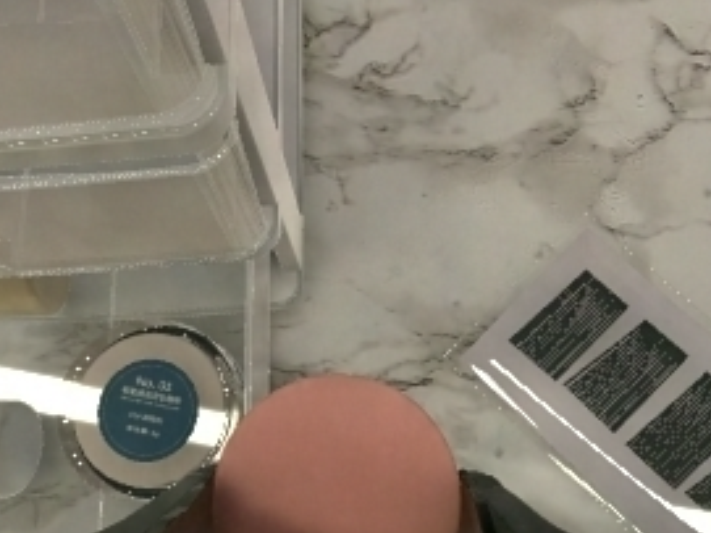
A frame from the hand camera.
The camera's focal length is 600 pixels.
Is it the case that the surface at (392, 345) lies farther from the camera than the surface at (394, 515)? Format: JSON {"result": true}
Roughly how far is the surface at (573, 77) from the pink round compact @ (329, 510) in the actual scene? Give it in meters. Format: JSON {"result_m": 0.224}
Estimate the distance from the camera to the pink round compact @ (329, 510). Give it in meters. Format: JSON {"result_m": 0.128}
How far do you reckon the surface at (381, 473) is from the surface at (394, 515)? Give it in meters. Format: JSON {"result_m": 0.009}
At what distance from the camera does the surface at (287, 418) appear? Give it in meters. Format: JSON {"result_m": 0.138}
